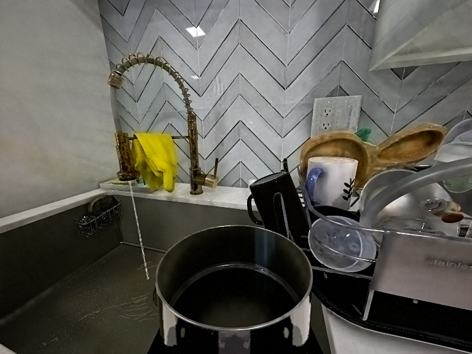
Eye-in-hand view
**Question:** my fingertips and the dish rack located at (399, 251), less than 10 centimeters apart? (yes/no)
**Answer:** No

